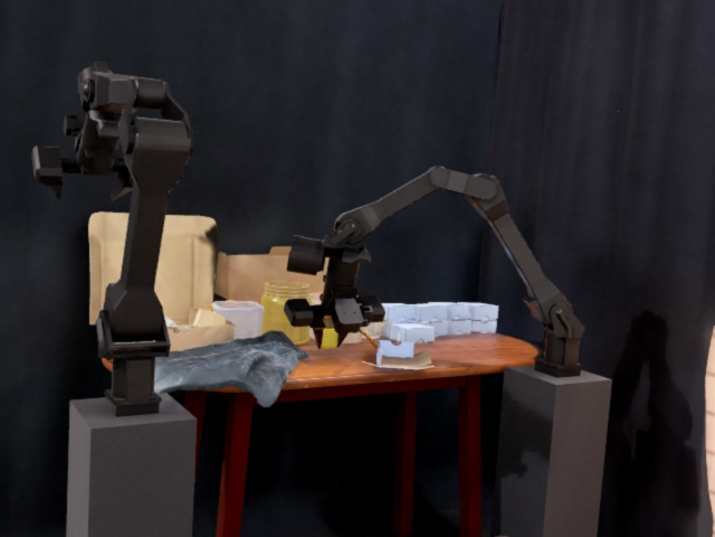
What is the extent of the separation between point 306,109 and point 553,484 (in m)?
0.98

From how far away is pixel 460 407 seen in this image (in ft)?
5.50

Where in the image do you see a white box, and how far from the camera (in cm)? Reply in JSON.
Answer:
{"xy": [422, 336], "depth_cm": 170.5}

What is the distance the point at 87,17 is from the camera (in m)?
1.59

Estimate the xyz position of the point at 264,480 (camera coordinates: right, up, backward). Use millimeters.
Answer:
(-223, -507, -1929)

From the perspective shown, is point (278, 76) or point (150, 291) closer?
point (150, 291)

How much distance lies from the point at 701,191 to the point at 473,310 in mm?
550

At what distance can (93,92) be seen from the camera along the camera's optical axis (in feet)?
3.89

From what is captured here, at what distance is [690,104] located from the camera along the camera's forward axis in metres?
1.60

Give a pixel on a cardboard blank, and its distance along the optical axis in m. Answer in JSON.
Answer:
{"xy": [396, 354], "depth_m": 1.545}

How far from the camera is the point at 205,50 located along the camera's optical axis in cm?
172.1

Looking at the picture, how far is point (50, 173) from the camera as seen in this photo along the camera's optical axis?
1282 mm

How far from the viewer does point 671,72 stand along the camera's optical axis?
1.65 metres

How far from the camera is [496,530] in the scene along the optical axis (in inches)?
61.66

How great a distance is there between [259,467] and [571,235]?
916 mm

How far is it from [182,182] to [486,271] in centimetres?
84.9

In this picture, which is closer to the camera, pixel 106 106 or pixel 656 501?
pixel 106 106

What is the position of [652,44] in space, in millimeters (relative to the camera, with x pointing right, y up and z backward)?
(617, 467, -1680)

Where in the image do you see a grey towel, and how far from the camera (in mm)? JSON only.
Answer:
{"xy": [258, 356], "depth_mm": 1350}
